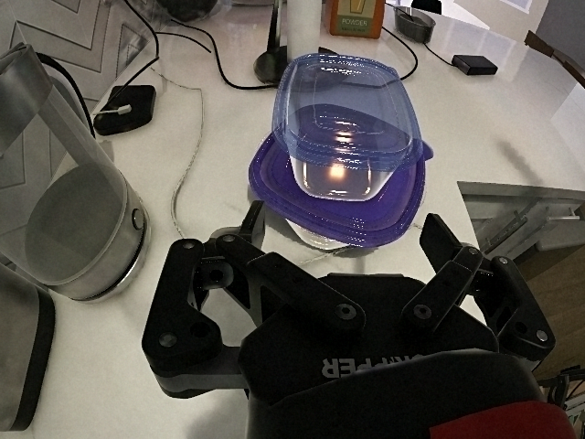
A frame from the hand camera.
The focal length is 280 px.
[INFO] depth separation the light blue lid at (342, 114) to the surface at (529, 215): 9.9 in
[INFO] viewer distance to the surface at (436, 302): 3.0 in
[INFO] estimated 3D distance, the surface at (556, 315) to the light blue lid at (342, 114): 73.5 in
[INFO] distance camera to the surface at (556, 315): 41.5 in
